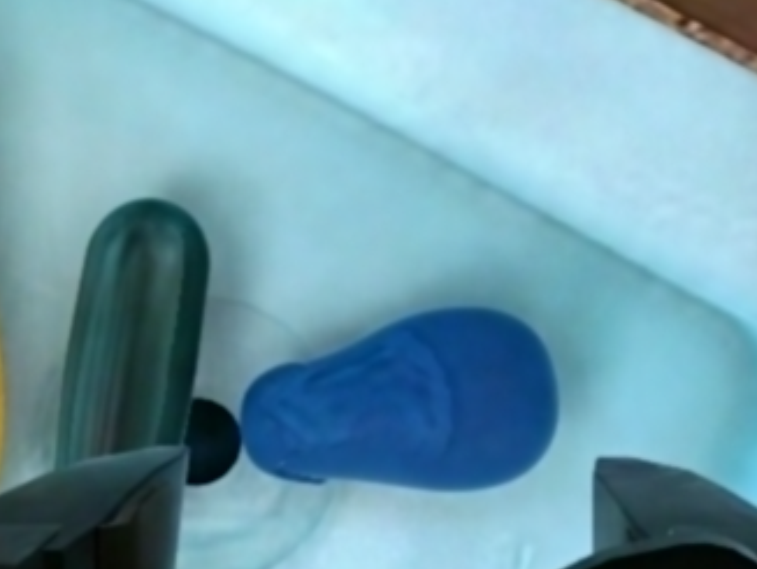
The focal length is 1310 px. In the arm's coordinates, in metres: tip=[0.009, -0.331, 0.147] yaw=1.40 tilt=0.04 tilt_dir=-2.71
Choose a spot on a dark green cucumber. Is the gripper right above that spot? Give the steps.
Dark green cucumber: pixel (152, 263)
Where the gripper would land: (417, 452)
Offset right in the picture ≈ -0.048 m
Offset up in the picture ≈ 0.032 m
Picture right, in the arm's axes = (cos(yaw), sin(yaw)) = (cos(1.40), sin(1.40)) = (0.170, 0.985)
Picture up, in the arm's axes = (-sin(yaw), cos(yaw)) = (-0.985, 0.170)
Move = offset right · picture right + offset up · picture up = -0.048 · (0.170, 0.985) + 0.032 · (-0.985, 0.170) = (-0.040, -0.042) m
Goal = tip + move = (0.009, -0.331) + (-0.040, -0.042) = (-0.031, -0.373) m
Length of the move = √((-0.040)² + (-0.042)²) = 0.058 m
Lined up (within 0.02 m)? 0.058 ≥ 0.02, so no
